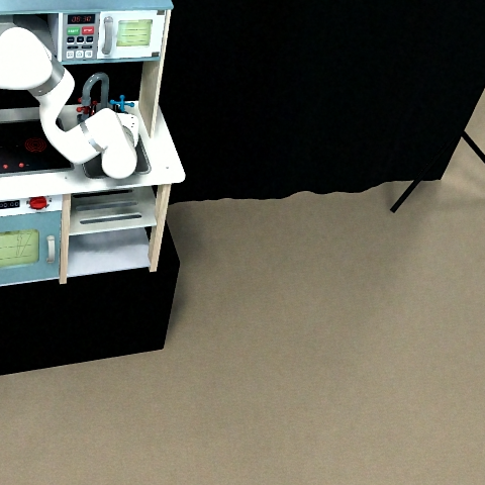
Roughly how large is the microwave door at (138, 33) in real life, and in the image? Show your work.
Physical size ≈ 14.4 cm
Opposite edges: (98, 35), (162, 33)
Apparent size = √((162 - 98)² + (35 - 33)²) = 64 px
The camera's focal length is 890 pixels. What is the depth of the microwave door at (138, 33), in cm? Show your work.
Distance = focal length × physical size / apparent size = 890 × 14.4 / 64 = 200.2 cm
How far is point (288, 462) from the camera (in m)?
2.622
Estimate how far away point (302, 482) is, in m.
2.588
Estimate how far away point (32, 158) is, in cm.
210.5
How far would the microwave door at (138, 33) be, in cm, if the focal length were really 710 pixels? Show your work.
Distance = focal length × physical size / apparent size = 710 × 14.4 / 64 = 159.8 cm
